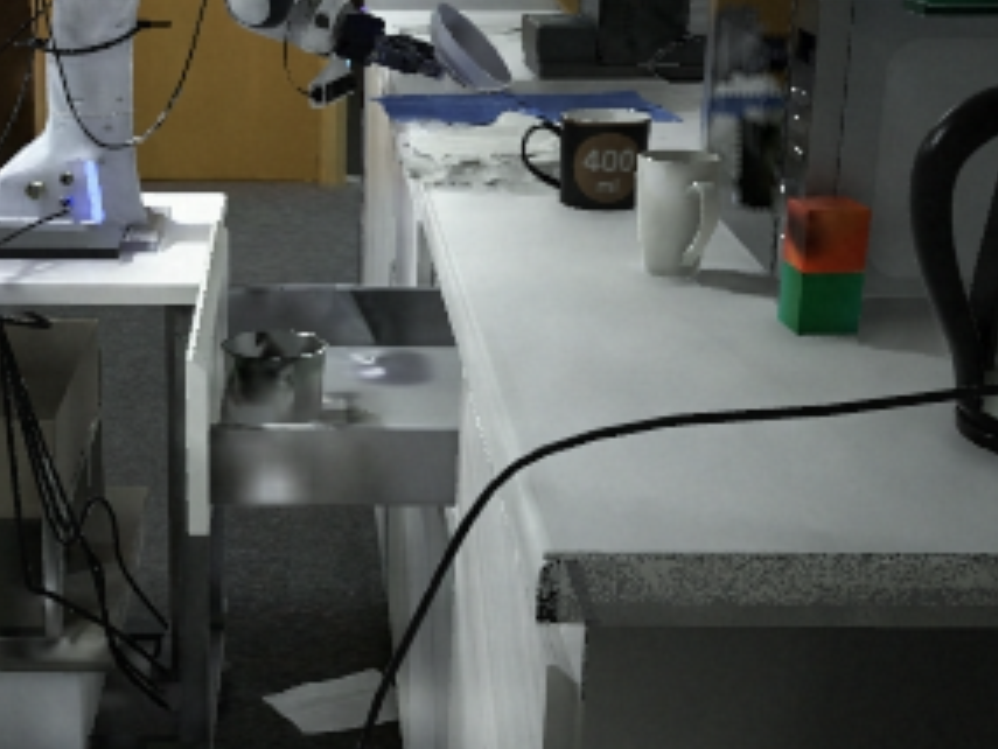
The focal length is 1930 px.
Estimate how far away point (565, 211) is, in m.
1.96
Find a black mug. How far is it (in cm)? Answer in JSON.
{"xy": [604, 145], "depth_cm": 193.3}
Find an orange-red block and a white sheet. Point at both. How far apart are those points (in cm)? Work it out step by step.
Orange-red block: pixel (842, 229), depth ≈ 148.2 cm
White sheet: pixel (316, 708), depth ≈ 289.0 cm
Gap across the image ≈ 65.7 cm
Depth gap = 289.0 - 148.2 = 140.8 cm
Distance = sqrt(gap across the image^2 + depth gap^2) = sqrt(65.7^2 + 140.8^2) = 155.4 cm
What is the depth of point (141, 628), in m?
2.94
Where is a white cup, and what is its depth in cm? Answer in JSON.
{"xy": [677, 215], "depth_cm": 166.0}
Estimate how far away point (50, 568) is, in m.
2.43
